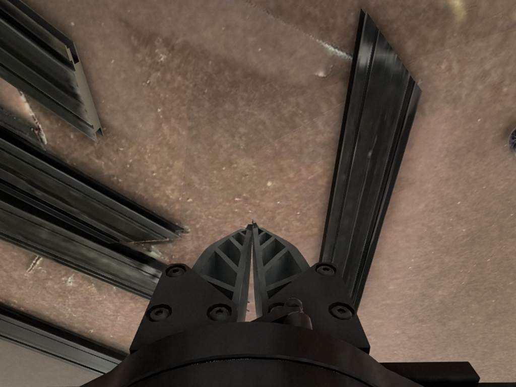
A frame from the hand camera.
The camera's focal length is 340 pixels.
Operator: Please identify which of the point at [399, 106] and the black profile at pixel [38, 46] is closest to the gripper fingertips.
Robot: The point at [399, 106].
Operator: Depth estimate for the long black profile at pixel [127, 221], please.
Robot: About 272 mm.
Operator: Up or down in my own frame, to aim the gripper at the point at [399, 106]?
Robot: Up.
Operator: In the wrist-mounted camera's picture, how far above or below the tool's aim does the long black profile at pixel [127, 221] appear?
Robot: Down by 54 mm.
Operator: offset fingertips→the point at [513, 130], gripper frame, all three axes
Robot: Right by 179 mm, up by 21 mm and forward by 88 mm.
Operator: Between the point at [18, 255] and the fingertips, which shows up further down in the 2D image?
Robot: The point at [18, 255].
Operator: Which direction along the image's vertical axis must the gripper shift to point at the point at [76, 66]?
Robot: Up.
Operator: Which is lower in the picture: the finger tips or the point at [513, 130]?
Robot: The finger tips.
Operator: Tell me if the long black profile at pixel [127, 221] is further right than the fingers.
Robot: No.
